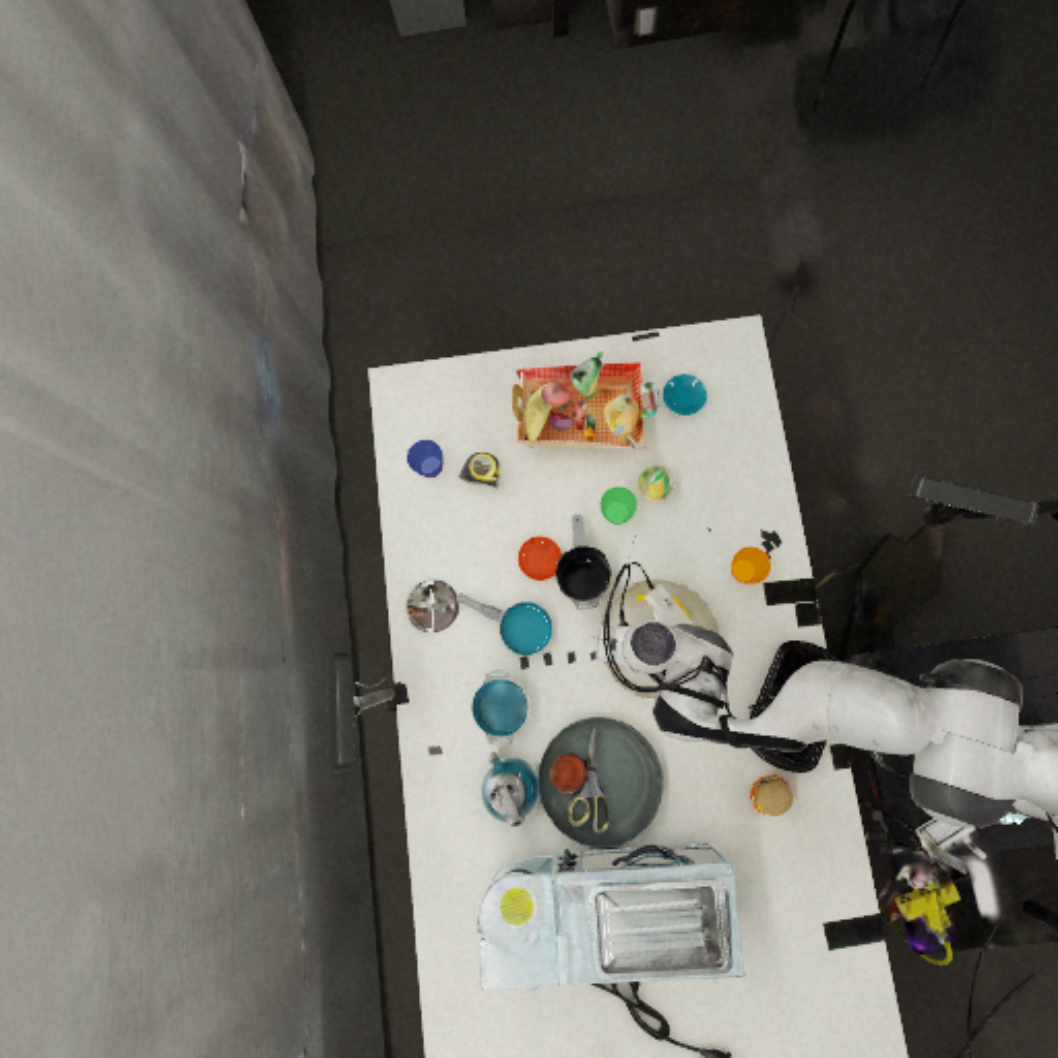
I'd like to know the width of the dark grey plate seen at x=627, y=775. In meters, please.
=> 0.25 meters
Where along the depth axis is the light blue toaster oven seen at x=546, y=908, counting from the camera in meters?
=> 1.31 meters
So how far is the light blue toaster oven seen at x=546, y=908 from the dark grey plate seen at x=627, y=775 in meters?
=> 0.32 meters
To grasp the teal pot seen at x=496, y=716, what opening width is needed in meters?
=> 0.12 meters
